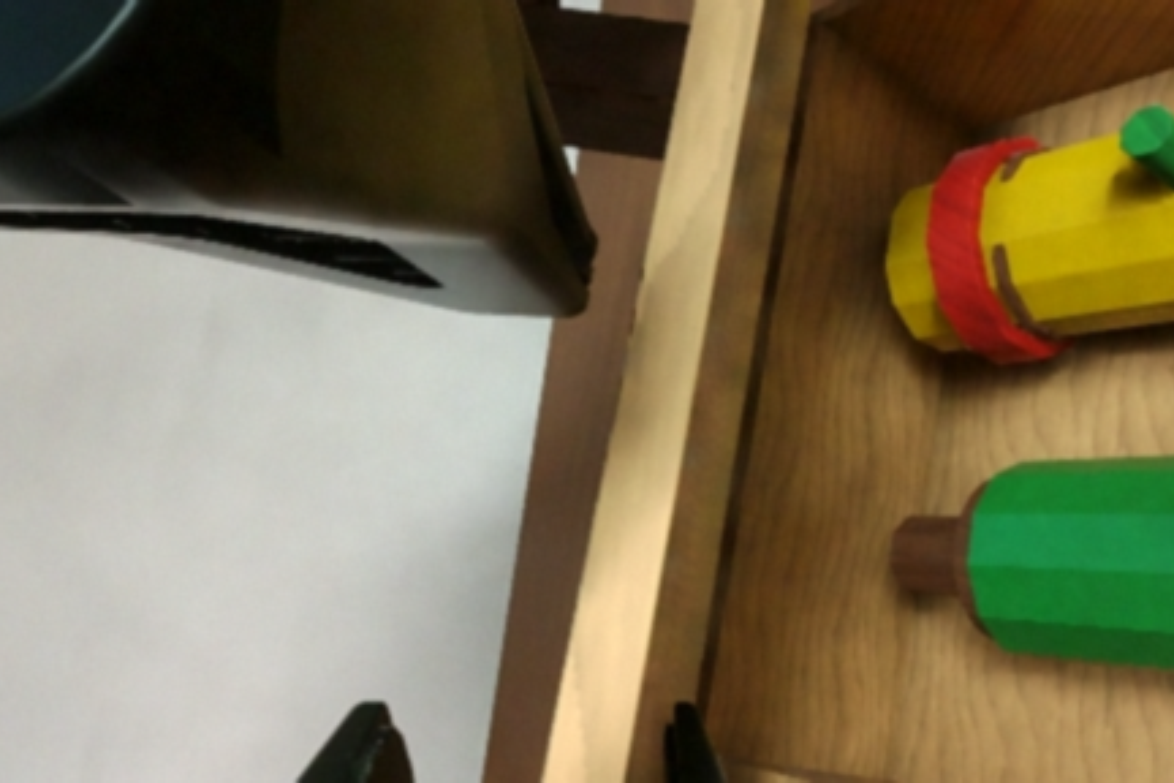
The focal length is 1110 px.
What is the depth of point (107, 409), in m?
0.369
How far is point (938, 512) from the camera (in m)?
0.296
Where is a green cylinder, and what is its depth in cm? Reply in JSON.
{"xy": [1137, 526], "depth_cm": 20.8}
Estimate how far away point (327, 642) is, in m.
0.402
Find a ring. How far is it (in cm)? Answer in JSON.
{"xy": [952, 270], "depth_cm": 25.4}
